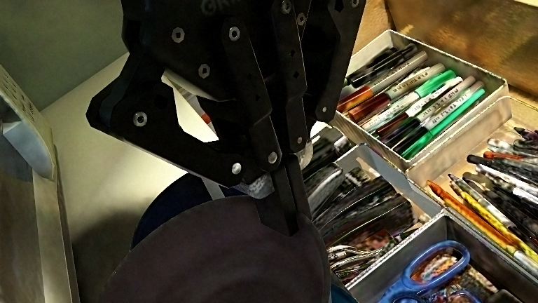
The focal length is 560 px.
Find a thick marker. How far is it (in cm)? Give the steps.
Position in the image: (387, 95)
Edge pixels: (349, 118), (443, 65)
Span in the image = √((443 − 349)² + (118 − 65)²) = 108 px
True span ≈ 14.4 cm
Distance = focal length × true span / span in the image = 560 × 14.4 / 108 = 74.7 cm
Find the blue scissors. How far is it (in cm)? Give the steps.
Position in the image: (405, 294)
Edge pixels: (410, 262), (433, 288)
Span in the image = √((433 − 410)² + (288 − 262)²) = 35 px
True span ≈ 3.5 cm
Distance = focal length × true span / span in the image = 560 × 3.5 / 35 = 56.0 cm
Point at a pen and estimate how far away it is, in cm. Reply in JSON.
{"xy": [511, 180], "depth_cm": 54.9}
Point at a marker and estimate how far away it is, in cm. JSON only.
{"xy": [392, 141], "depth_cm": 65.2}
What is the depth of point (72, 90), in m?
0.754
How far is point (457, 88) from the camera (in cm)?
66.9
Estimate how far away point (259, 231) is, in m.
0.281
